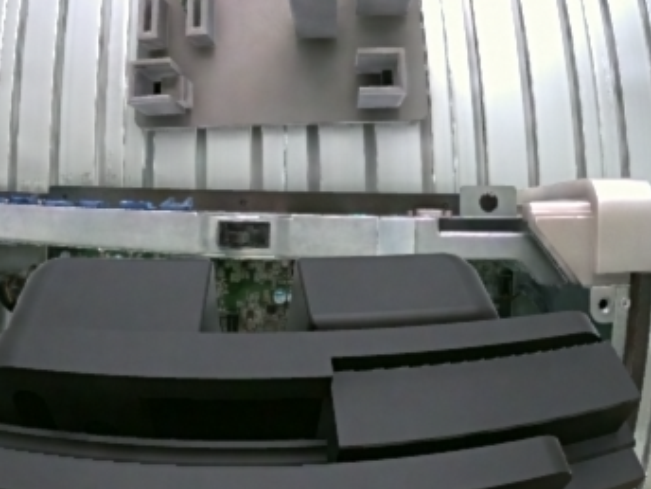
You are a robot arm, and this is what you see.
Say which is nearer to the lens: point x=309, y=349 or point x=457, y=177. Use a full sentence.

Between point x=309, y=349 and point x=457, y=177, the one more in the foreground is point x=309, y=349.

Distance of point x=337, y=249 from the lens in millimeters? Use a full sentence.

The depth of point x=337, y=249 is 196mm.

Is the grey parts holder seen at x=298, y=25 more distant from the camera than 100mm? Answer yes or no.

Yes.

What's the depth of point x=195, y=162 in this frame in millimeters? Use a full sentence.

Point x=195, y=162 has a depth from the camera of 371mm.

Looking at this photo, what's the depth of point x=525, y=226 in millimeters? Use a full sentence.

Looking through the camera, point x=525, y=226 is about 211mm away.

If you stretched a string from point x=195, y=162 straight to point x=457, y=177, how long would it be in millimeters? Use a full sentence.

Measured point to point, point x=195, y=162 and point x=457, y=177 are 186mm apart.

